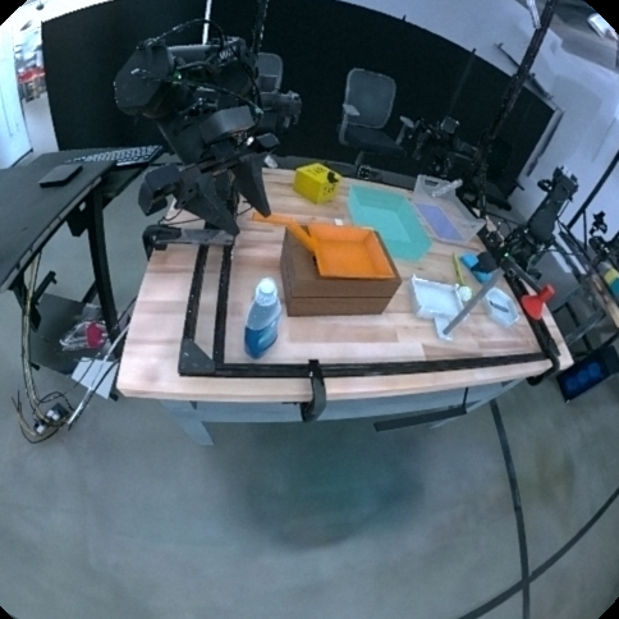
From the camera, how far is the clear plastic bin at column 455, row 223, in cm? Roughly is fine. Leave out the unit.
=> 76
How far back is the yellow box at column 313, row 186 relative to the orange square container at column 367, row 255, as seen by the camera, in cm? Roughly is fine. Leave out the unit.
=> 23
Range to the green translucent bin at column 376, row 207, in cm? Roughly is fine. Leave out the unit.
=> 86
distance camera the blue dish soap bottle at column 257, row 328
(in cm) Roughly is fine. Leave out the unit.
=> 40
